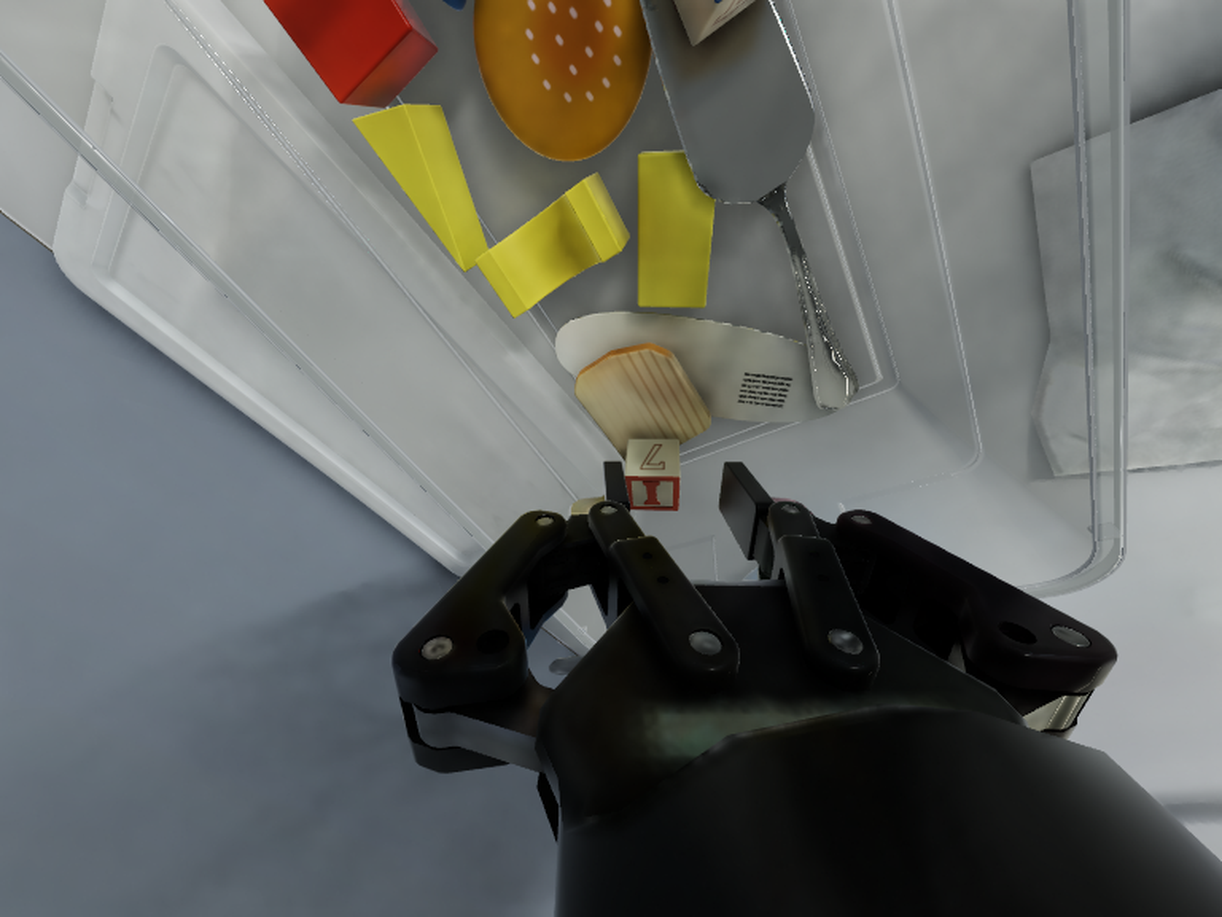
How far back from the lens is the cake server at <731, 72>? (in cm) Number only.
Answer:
15.6
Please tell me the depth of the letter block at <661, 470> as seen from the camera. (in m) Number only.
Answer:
0.237
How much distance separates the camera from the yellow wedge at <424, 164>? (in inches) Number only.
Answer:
6.8
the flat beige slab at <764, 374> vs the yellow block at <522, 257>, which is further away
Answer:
flat beige slab
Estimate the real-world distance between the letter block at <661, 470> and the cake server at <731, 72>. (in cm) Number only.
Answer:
16.6
